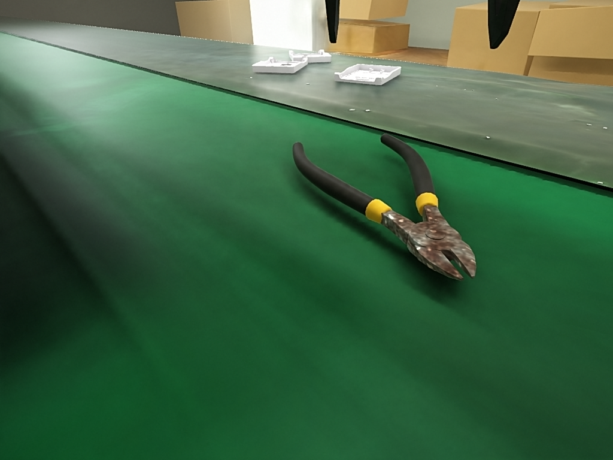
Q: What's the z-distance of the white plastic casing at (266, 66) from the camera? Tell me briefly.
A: Somewhere near 53.0 centimetres.
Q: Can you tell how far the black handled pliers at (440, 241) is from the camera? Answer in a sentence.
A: It's roughly 14.6 centimetres from the lens.
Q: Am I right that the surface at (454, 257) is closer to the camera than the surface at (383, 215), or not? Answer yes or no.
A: yes
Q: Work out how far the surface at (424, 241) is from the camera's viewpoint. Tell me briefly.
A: Around 14.6 centimetres.
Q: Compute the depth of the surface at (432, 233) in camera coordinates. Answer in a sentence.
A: It's roughly 15.0 centimetres from the lens.
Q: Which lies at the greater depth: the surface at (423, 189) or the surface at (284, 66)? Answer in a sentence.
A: The surface at (284, 66) is the more distant one.
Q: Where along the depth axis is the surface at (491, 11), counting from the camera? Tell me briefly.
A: Approximately 18.8 centimetres.
